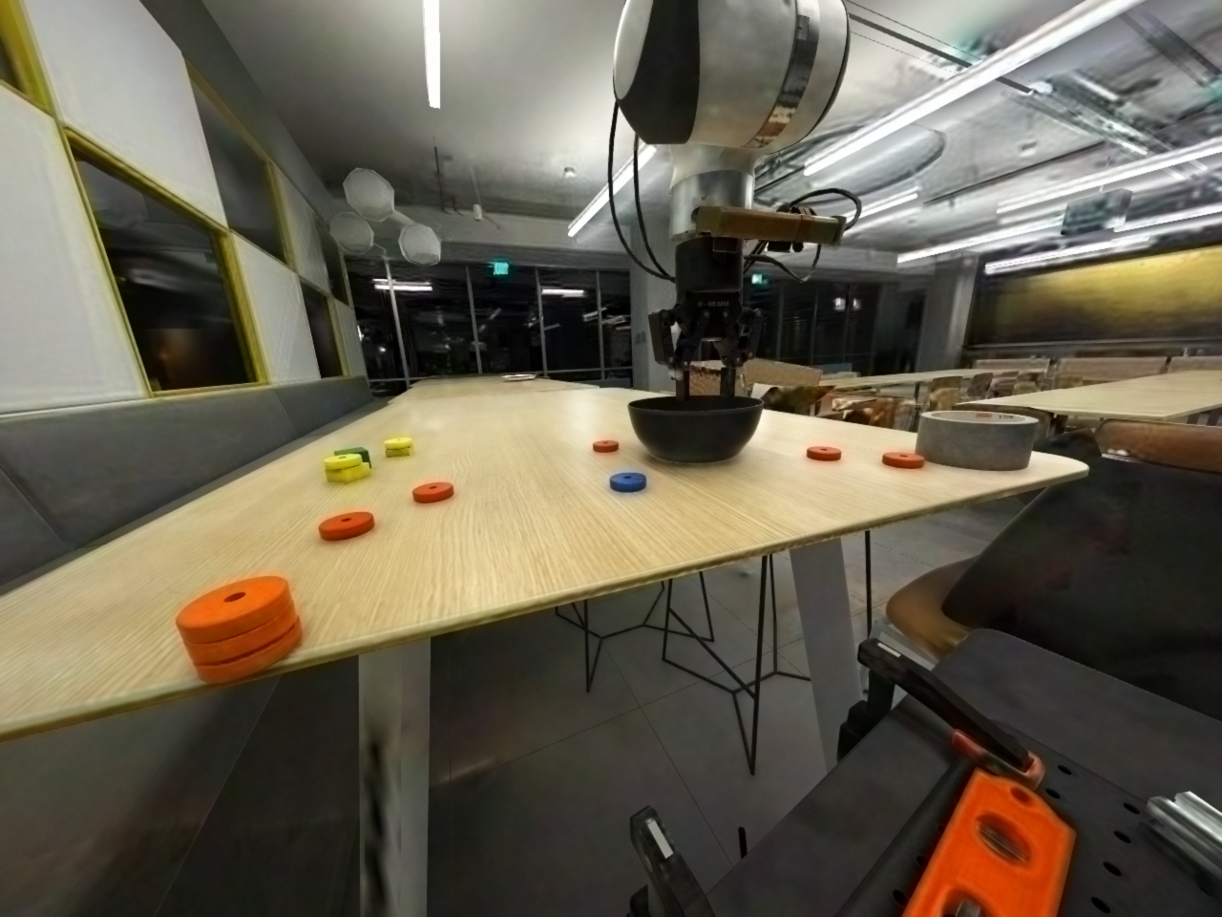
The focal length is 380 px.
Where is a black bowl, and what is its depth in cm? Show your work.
Location: (667, 433)
Edge pixels: (633, 429), (755, 429)
Apparent size = 755 - 633 = 122 px
Real size ≈ 14.4 cm
Distance = focal length × real size / apparent size = 380 × 14.4 / 122 = 44.9 cm
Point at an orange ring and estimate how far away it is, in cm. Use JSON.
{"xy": [225, 607], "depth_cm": 16.5}
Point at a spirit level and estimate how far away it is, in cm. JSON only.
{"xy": [1027, 843], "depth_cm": 19.2}
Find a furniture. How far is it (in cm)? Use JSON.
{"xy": [764, 564], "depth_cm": 98.2}
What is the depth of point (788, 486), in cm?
37.1
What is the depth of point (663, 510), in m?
0.326
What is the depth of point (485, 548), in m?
0.273
